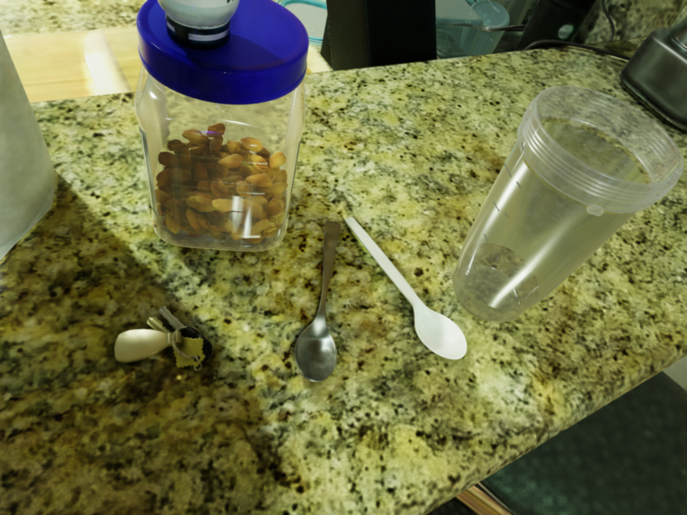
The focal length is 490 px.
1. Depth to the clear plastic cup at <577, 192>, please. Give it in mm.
~293mm
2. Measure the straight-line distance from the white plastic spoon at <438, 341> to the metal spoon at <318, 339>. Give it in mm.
~102mm
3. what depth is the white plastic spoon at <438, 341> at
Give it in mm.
~409mm
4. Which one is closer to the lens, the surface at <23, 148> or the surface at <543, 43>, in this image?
the surface at <23, 148>
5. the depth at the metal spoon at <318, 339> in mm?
~388mm
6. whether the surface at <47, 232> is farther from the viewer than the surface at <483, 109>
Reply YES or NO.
NO
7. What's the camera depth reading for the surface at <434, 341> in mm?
~408mm
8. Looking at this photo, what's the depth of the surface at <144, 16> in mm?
~314mm
